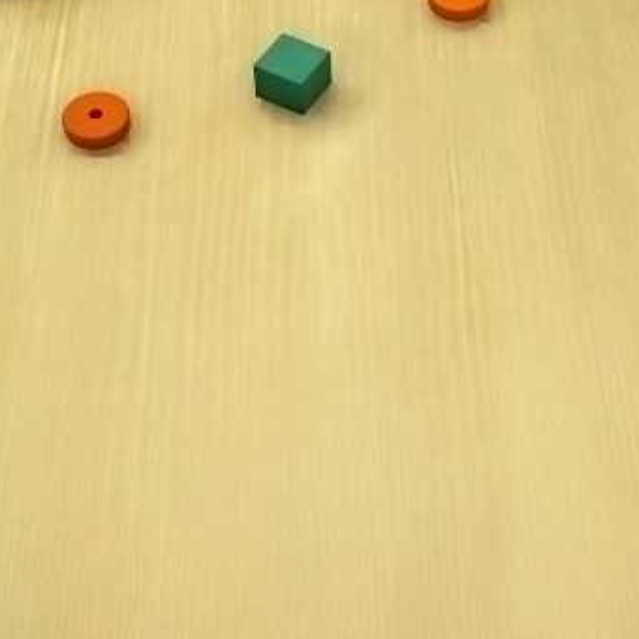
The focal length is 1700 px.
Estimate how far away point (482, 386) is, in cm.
82.7
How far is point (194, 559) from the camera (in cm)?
76.2
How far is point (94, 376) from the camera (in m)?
0.829
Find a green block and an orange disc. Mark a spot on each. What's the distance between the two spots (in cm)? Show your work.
Green block: pixel (288, 72), depth: about 93.9 cm
Orange disc: pixel (459, 0), depth: about 100.2 cm
Offset in the image plane: about 10.7 cm
Depth offset = 100.2 - 93.9 = 6.3 cm
Distance = sqrt(offset in the image plane^2 + depth offset^2) = sqrt(10.7^2 + 6.3^2) = 12.4 cm
